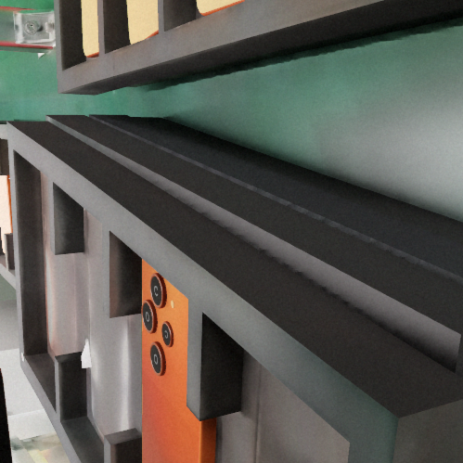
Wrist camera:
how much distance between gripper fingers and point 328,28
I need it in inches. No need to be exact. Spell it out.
ten inches
